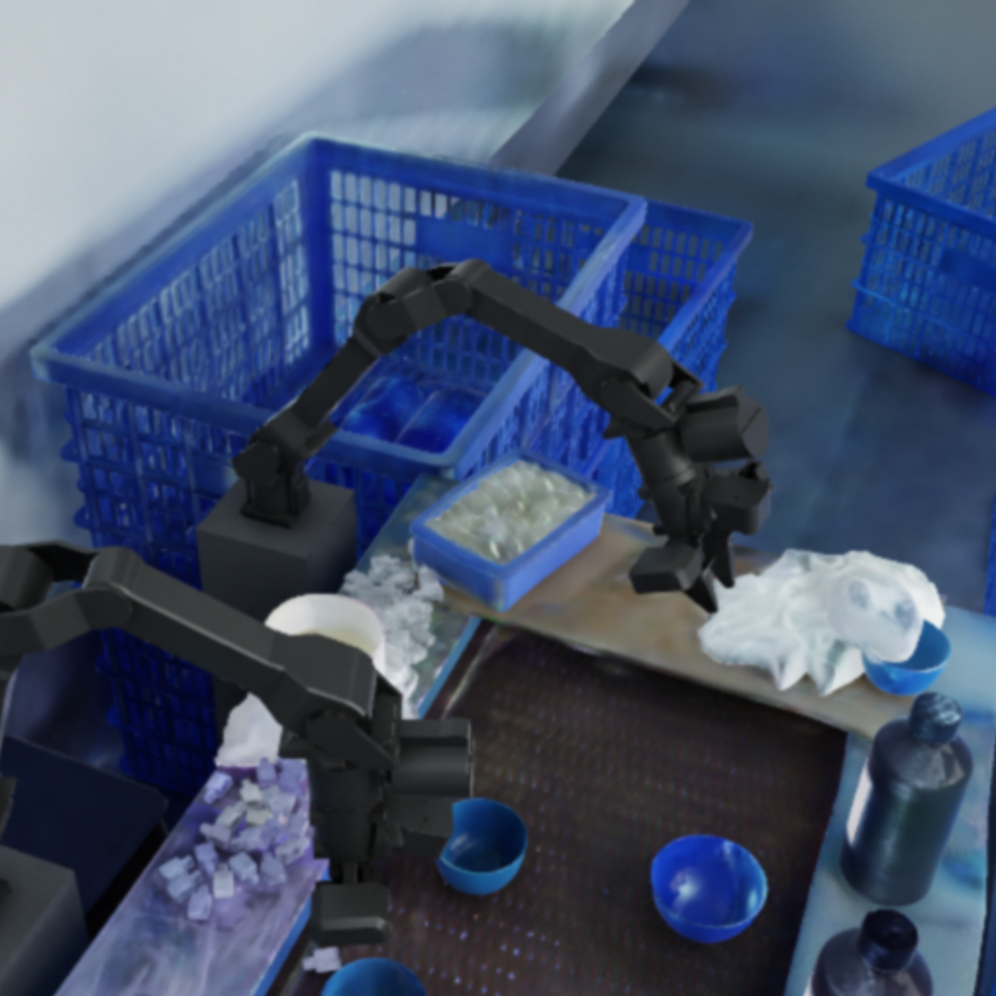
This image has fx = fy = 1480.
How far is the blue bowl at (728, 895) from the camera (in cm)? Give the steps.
True size ≈ 10.0 cm
Edges: (651, 889), (766, 889)
Size in pixels = 766 − 651 = 115 px
Distance = focal length × true size / size in pixels = 1480 × 10.0 / 115 = 128.7 cm
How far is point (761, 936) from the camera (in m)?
1.330
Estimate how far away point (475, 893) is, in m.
1.333
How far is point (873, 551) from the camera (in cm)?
298.5
